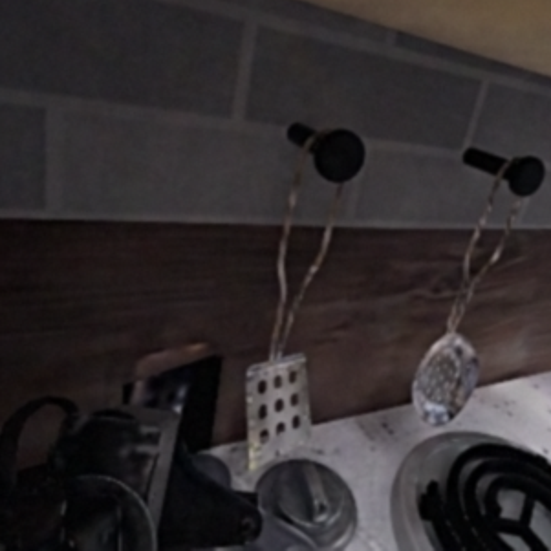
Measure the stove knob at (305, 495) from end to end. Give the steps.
Actual size: about 3.6 cm
Edges: (276, 478), (340, 517)
Size in pixels = sqrt((340 - 276)^2 + (517 - 478)^2) = 75 px
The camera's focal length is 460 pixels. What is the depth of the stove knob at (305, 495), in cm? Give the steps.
Depth = focal length * actual size / size in pixels = 460 * 3.6 / 75 = 22.1 cm
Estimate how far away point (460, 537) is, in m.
0.223
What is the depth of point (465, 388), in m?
0.243
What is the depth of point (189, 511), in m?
0.167
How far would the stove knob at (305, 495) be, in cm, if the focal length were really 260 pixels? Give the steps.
Depth = focal length * actual size / size in pixels = 260 * 3.6 / 75 = 12.5 cm
